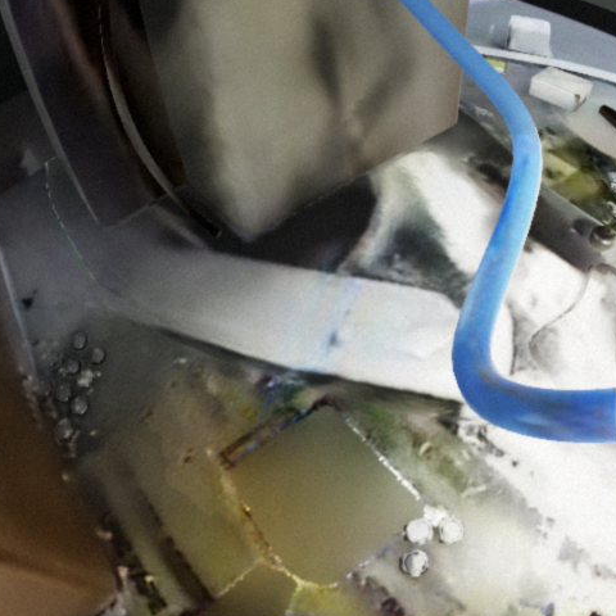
From the camera's viewpoint, the farther of the point at (x=41, y=538) and the small white block at (x=528, y=39) is the small white block at (x=528, y=39).
The distance from the camera to the point at (x=320, y=63) is 18cm.
The point at (x=377, y=213) has a depth from the camera of 23cm.
Depth-wise, of the point at (x=304, y=299) and the point at (x=162, y=232), the nearer is the point at (x=304, y=299).
Looking through the camera, the point at (x=398, y=214) is about 23cm away.
The distance between the lens and the point at (x=316, y=157) is 22cm.
